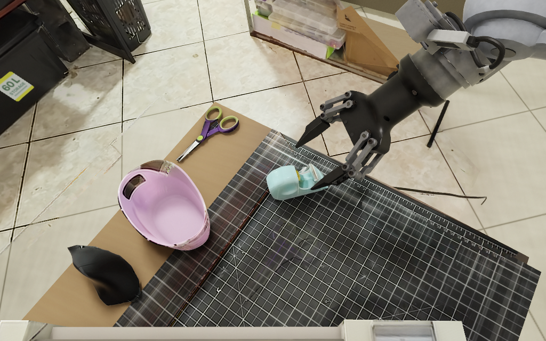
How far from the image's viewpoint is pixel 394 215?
1.739 feet

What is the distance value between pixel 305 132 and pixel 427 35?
0.21 meters

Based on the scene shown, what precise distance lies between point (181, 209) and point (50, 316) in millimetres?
232

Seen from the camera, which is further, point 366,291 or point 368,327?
point 366,291

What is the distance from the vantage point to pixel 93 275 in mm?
467

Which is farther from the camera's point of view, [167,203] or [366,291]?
[167,203]

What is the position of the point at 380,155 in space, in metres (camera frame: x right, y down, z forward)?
(0.134, -0.019, 0.436)

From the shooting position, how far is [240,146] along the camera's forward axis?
619mm

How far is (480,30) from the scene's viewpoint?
343 millimetres

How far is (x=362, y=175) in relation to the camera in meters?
0.44

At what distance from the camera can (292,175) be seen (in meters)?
0.52

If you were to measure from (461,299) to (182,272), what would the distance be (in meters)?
0.38

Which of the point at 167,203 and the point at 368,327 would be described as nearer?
the point at 368,327

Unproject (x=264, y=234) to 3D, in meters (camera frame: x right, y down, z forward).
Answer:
(-0.013, 0.096, 0.532)

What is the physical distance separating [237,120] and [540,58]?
0.44 m

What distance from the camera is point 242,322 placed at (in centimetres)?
47.3

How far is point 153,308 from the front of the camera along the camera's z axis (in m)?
0.49
